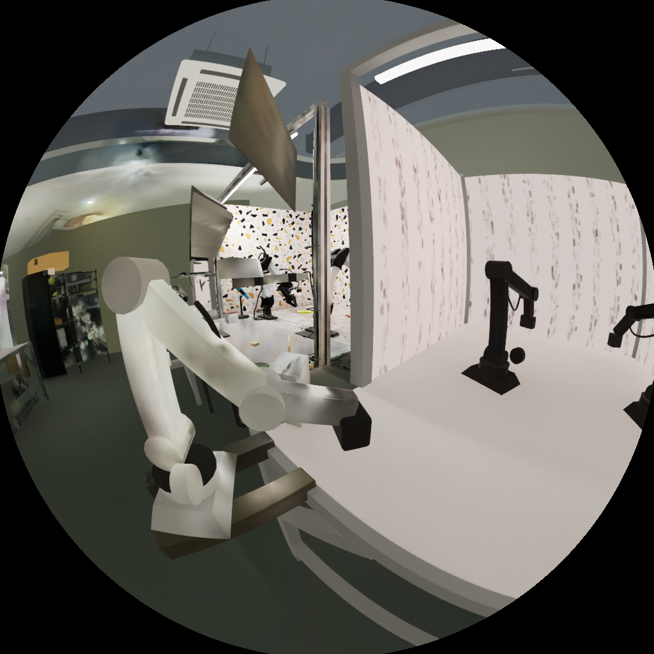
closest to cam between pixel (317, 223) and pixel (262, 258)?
Pixel (317, 223)

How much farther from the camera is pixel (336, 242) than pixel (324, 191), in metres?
1.42 metres

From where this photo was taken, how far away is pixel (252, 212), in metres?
1.71 metres

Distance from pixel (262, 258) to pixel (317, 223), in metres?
1.00 metres

